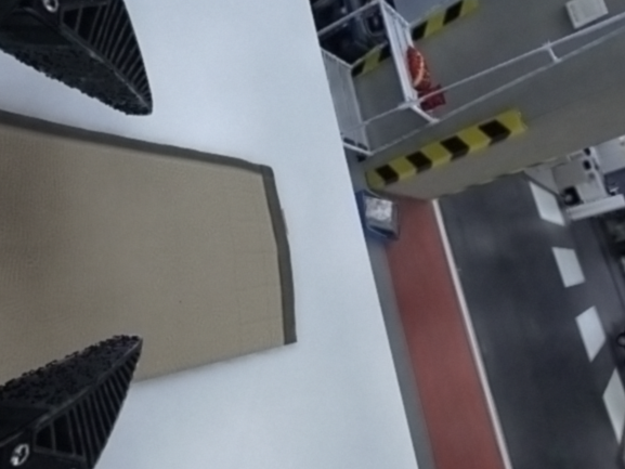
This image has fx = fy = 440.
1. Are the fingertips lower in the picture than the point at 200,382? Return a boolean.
False
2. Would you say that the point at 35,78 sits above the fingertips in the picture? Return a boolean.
True
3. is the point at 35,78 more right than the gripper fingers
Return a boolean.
False
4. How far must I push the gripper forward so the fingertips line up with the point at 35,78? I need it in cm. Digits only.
6.8
